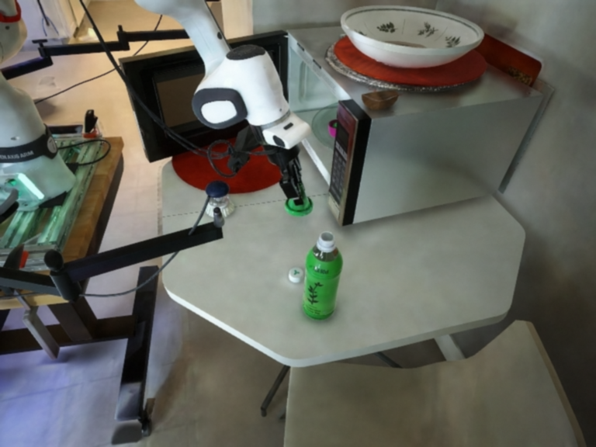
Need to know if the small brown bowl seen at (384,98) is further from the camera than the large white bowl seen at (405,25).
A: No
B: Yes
A
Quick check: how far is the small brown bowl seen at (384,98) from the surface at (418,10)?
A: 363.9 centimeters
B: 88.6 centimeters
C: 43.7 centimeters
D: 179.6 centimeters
C
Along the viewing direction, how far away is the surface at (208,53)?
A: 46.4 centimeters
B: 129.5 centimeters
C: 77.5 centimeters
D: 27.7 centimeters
C
